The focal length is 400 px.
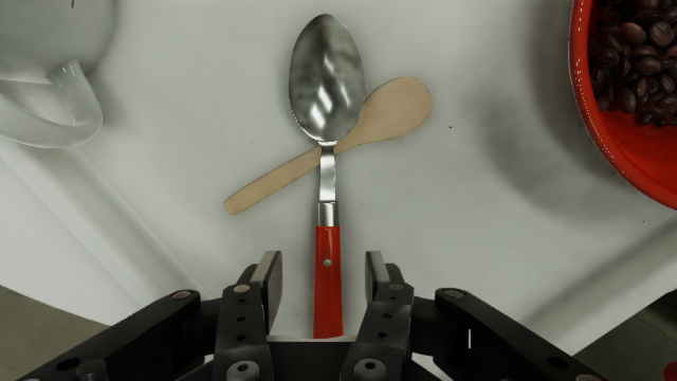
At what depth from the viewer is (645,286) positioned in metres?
0.21

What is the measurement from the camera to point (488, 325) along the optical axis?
0.360 ft

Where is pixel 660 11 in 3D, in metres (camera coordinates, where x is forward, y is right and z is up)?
(0.180, 0.144, 0.080)

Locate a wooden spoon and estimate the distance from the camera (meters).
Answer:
(384,104), 0.217 meters

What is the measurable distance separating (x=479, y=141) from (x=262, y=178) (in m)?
0.12

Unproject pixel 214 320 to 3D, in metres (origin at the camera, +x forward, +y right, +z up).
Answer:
(0.129, -0.040, -0.042)

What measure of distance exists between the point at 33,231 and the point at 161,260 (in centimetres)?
8.2

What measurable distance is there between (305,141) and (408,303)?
123mm

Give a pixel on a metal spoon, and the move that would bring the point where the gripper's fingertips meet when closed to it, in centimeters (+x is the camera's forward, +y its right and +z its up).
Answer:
(322, 86), offset (3.0, -0.2, 9.1)

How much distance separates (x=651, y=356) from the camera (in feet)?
3.41

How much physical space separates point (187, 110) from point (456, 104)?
147 mm

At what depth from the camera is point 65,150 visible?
222mm

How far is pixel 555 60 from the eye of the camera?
214 millimetres

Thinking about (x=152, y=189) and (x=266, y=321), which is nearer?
(x=266, y=321)

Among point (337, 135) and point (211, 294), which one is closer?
point (337, 135)

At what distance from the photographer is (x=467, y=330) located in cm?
12.9

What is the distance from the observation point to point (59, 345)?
3.446ft

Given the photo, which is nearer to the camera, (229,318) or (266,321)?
(229,318)

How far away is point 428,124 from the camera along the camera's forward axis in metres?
0.22
